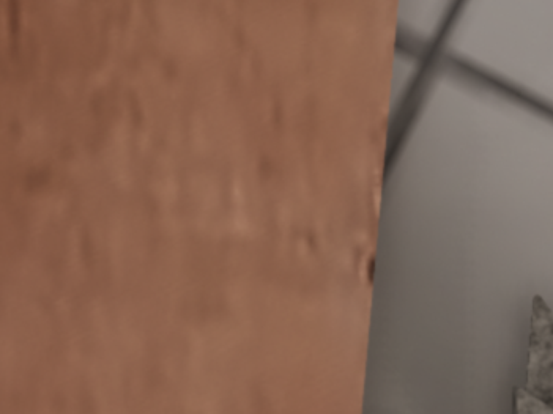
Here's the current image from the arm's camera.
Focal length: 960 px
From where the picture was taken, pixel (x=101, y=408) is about 23 cm away.
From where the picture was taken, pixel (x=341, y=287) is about 23 cm away.
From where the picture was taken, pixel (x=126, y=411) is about 23 cm away.
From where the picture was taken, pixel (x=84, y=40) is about 23 cm away.
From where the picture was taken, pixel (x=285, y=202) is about 23 cm away.
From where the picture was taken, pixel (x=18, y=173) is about 23 cm away.
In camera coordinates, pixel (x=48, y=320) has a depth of 23 cm.
